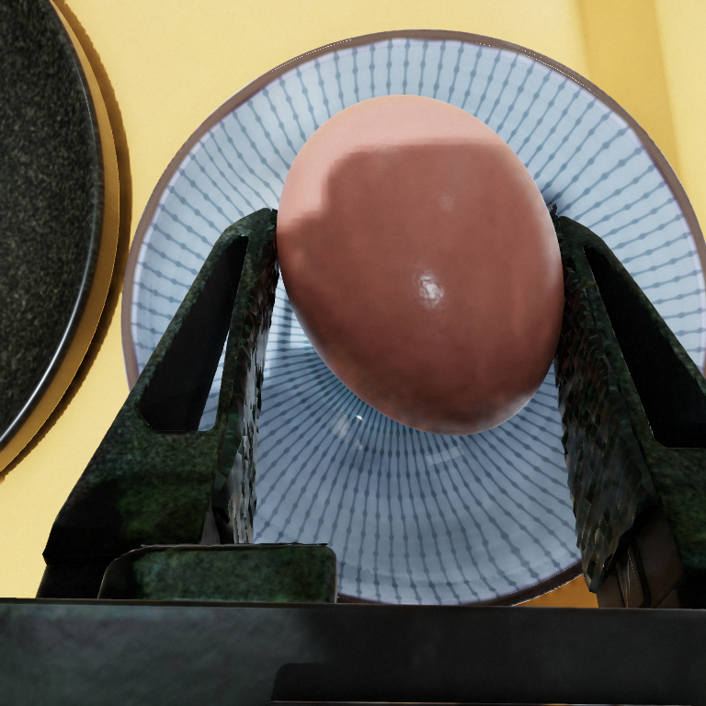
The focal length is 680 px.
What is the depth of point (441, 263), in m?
0.088
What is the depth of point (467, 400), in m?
0.094
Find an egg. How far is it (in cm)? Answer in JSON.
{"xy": [407, 247], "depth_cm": 8.9}
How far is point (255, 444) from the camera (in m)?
0.097
